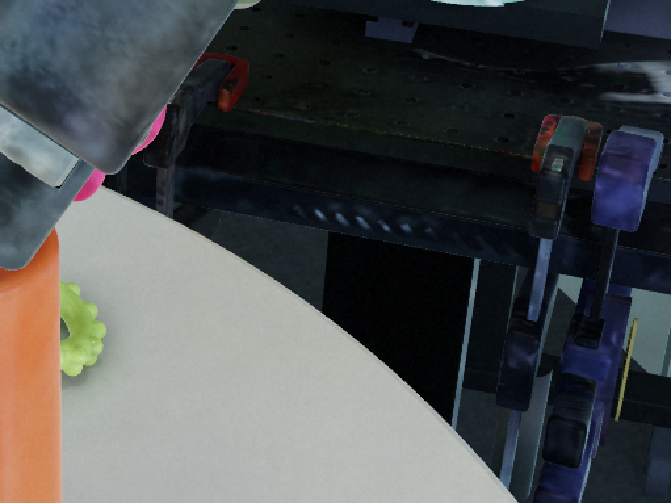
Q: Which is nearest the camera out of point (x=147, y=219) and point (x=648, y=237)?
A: point (x=147, y=219)
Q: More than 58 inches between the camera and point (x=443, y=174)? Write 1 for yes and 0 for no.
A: 0
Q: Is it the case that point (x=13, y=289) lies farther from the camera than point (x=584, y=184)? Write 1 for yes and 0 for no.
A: 0
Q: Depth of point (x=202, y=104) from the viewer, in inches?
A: 32.2 inches
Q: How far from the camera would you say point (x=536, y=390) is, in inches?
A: 35.1 inches
